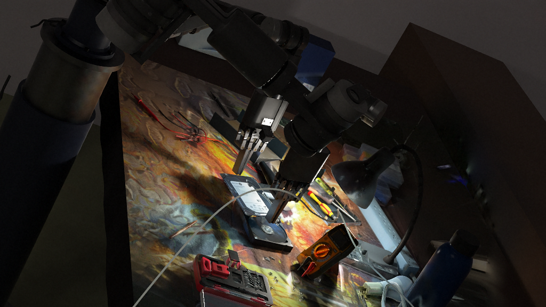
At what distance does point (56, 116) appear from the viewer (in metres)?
2.345

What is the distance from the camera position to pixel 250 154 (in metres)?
2.538

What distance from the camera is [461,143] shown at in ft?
11.306

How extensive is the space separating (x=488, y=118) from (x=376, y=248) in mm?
1070

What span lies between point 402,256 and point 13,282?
3.018ft

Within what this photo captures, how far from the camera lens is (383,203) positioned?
2.892 meters

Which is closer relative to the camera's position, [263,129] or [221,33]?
[221,33]

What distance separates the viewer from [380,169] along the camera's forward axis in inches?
98.18

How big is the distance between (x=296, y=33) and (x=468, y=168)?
113.4 centimetres

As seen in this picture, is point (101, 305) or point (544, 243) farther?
point (101, 305)

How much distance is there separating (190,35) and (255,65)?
1.261m

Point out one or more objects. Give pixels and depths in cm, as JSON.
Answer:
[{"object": "blue flask", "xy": [447, 281], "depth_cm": 234.3}, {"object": "black desk lamp", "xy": [348, 176], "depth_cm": 248.1}, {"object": "multimeter", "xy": [330, 258], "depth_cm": 239.8}]

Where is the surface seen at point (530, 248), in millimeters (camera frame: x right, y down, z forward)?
(687, 253, 2950)

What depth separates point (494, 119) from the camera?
3.582m

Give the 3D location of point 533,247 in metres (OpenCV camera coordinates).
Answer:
(0.693, 0.249, 2.939)

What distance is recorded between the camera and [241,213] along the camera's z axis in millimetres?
2484

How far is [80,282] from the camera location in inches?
127.86

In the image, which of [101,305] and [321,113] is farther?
[101,305]
